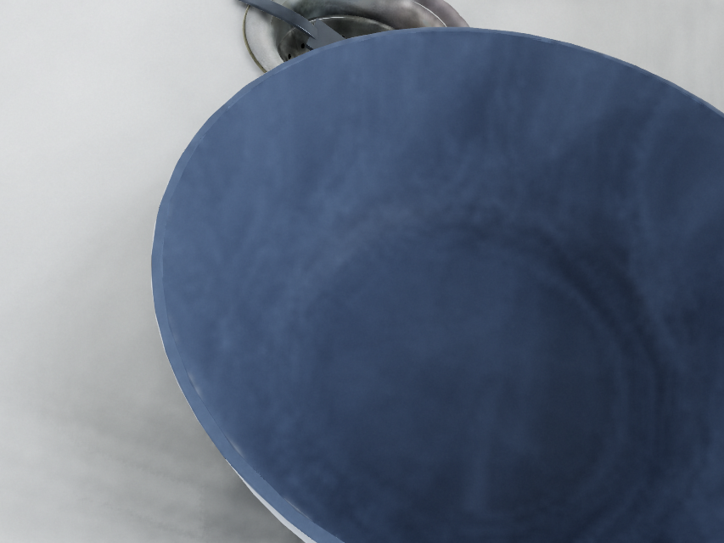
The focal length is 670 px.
The point at <50, 333> and the point at <376, 76>: distance, in inches? No need to be exact.
about 5 inches
The point at <209, 302> and the point at <468, 244>: distance, in inches? No need to be exact.
about 4 inches
The point at <485, 194> and the point at <92, 298>: distance, in inches? No need to be exact.
about 5 inches
Check whether the point at <209, 302> lies at a greater depth than the point at <92, 298>.
no
What's the z-distance of the point at <613, 309> from the camera, in inches? No need to be exact.
about 9 inches
